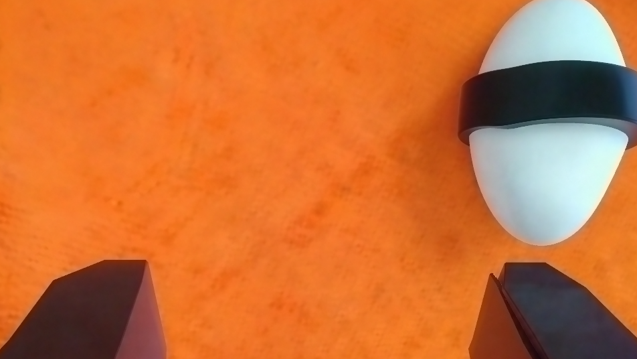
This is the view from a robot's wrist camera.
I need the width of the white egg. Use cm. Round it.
4 centimetres.
